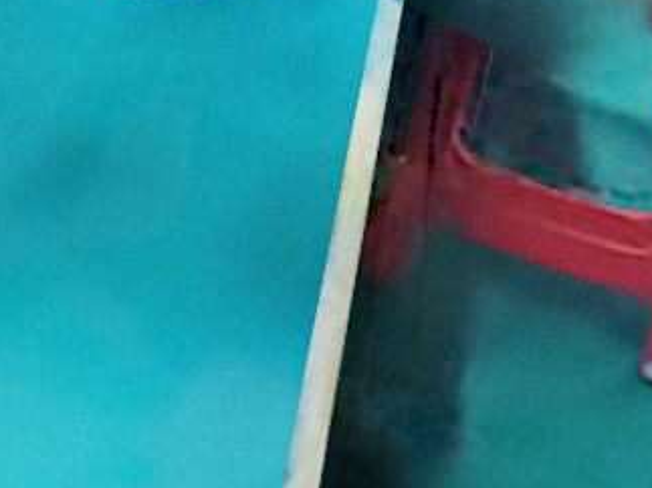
I want to know how far the spot at pixel 566,228 is from the camera. Answer in inches.
=> Approximately 39.3 inches
What's the depth to the spot at pixel 471,172 in inches?
=> Approximately 38.0 inches
Could you work out the distance between the spot at pixel 566,228 and the spot at pixel 471,172 in inches?
=> Approximately 4.2 inches
Find out if the spot at pixel 467,75 is farther than 55 inches from the camera
True or false?
=> False
Taking depth into account, what's the distance between the spot at pixel 620,271 and the spot at pixel 467,75 in inches?
=> Approximately 10.3 inches
What distance separates the spot at pixel 515,200 from the spot at pixel 398,208 in inches?
=> Approximately 4.1 inches
Could you estimate how far the spot at pixel 398,208 is from the camera in inches?
=> Approximately 39.7 inches
Range to the spot at pixel 620,271 in inches?
=> Approximately 40.4 inches
